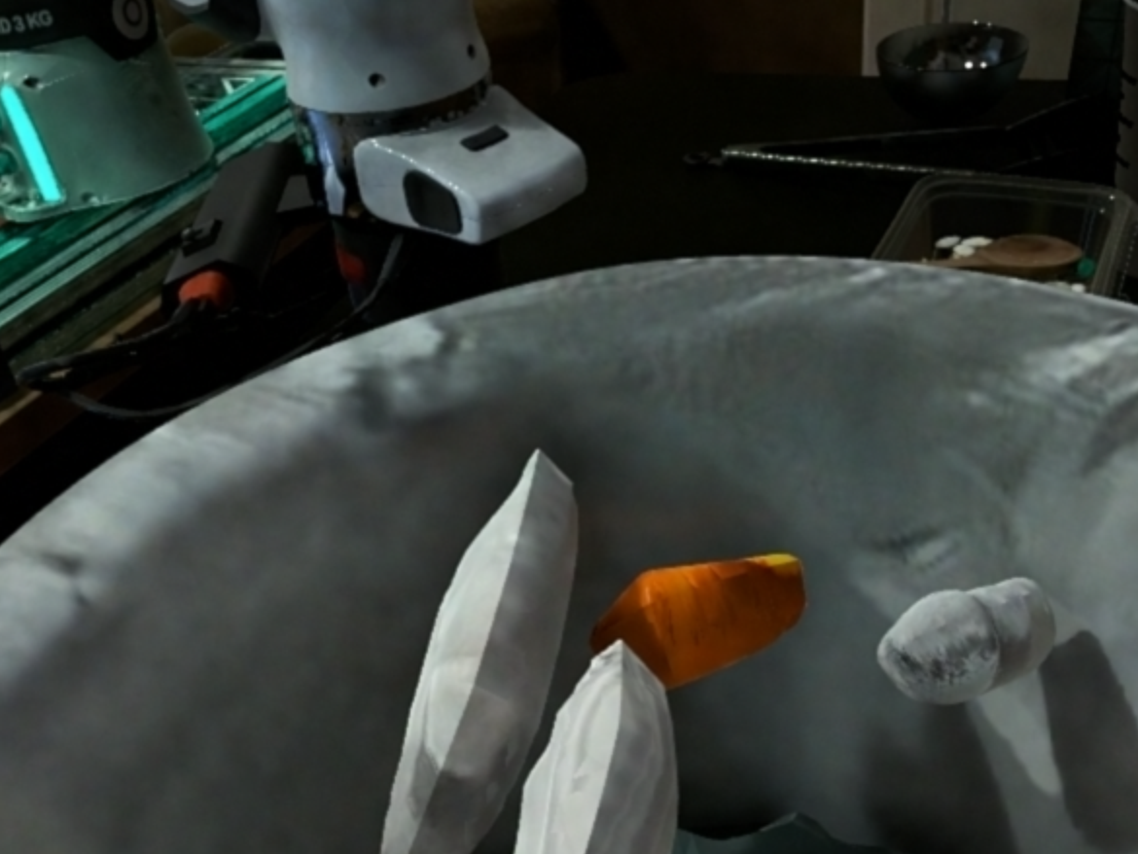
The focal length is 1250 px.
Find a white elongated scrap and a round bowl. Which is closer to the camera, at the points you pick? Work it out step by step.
White elongated scrap: at (615, 804), depth ≈ 17.5 cm
Round bowl: at (938, 78), depth ≈ 99.8 cm
Comparison: 17.5 < 99.8
Closer to the camera: white elongated scrap
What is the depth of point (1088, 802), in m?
0.283
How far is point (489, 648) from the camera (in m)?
0.216
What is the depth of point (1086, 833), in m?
0.287
